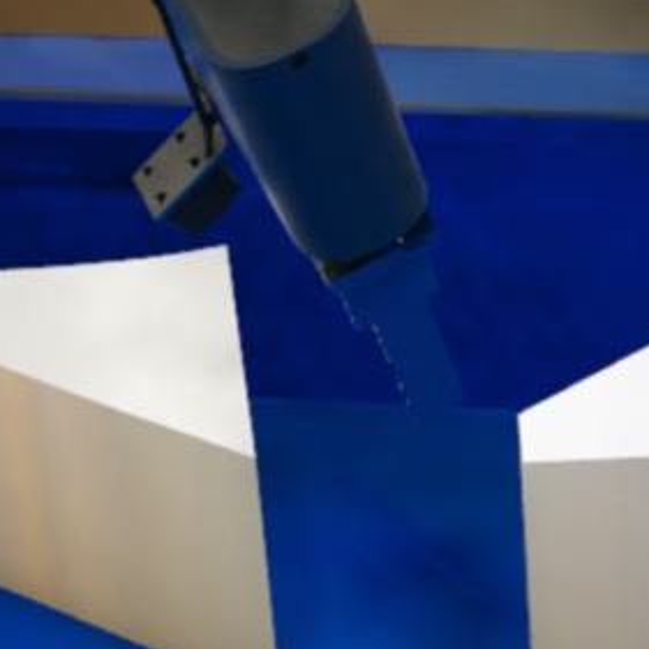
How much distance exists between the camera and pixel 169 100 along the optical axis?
1.404 meters

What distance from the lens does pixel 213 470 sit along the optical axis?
4.149ft

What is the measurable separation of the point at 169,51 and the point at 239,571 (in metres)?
0.256

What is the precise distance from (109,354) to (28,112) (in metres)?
0.146

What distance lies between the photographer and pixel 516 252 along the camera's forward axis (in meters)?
1.417

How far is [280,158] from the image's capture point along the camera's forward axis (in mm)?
1056

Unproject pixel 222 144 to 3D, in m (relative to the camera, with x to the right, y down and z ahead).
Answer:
(-0.032, -0.058, 1.125)

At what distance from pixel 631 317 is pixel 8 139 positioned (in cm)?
26.4

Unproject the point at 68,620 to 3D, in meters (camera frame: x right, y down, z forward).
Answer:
(-0.099, 0.114, 1.359)

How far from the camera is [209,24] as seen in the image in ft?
3.454

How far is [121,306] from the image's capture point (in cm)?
134.1

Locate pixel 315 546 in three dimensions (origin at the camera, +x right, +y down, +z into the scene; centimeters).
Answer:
(-0.4, 8.8, 138.7)

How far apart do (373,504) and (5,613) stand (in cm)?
15.5

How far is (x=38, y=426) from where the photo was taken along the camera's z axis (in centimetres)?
131.6

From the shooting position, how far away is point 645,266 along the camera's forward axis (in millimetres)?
1408

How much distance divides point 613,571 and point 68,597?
0.742ft

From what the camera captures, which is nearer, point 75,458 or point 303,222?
point 303,222

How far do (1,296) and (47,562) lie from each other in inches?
4.09

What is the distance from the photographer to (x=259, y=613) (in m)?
1.288
